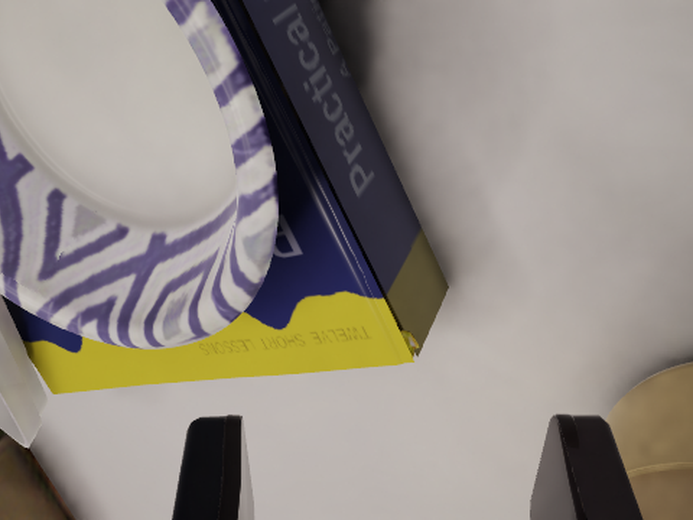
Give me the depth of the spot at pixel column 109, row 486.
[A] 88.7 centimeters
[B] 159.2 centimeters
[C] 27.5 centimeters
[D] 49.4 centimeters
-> D
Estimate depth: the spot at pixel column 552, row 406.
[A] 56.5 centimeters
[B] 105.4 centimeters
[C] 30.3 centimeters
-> C
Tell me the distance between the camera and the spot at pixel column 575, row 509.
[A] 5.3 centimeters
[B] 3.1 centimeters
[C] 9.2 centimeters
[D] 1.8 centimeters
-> C
